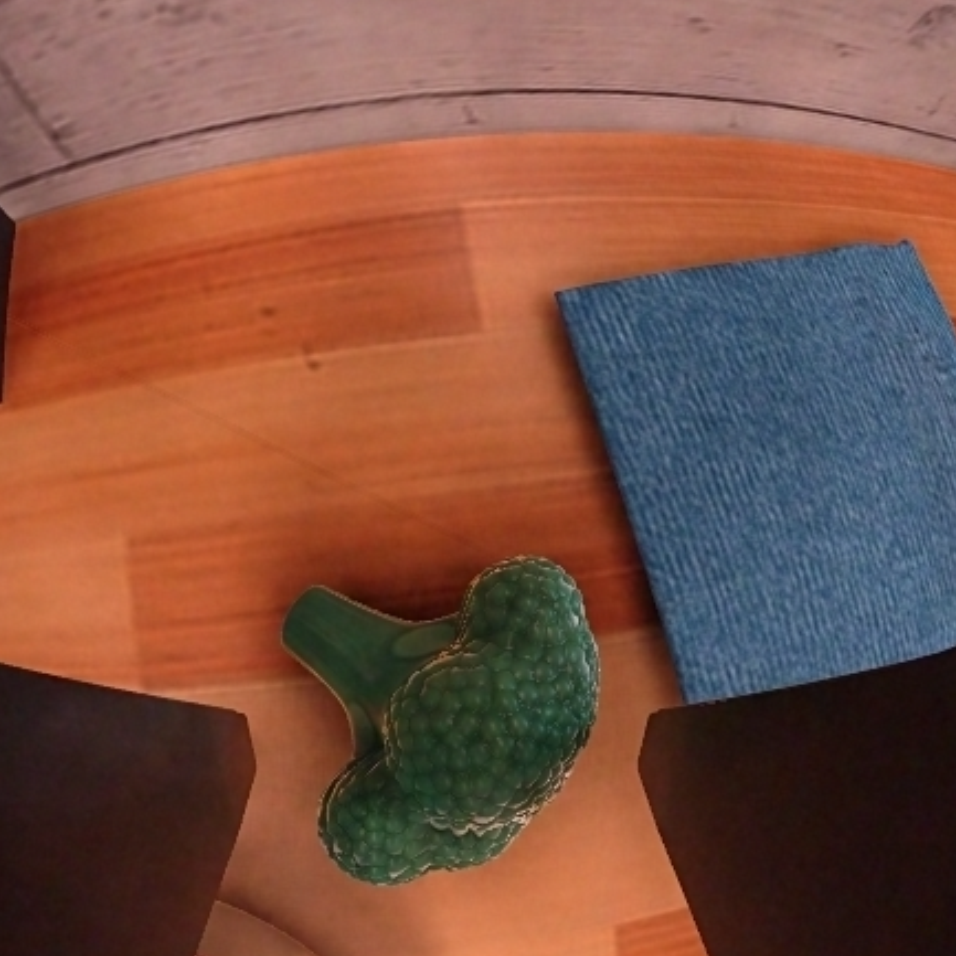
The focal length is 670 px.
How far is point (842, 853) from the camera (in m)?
0.04
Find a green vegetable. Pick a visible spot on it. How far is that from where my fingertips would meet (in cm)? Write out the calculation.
Where the fingertips would meet: at (448, 743), depth: about 9.6 cm
Green vegetable: at (511, 731), depth: about 8.1 cm
Forward = object depth - fingertip depth = 8.1 - 9.6 = -1.5 cm
Right of the fingertips: about 0.7 cm
Down from the fingertips: about -0.6 cm
Total distance = sqrt(forward^2 + right^2 + down^2) = sqrt((-1.5)^2 + 0.7^2 + (-0.6)^2) = 1.8 cm
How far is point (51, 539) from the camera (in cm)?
11.9
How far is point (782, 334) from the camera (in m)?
0.12
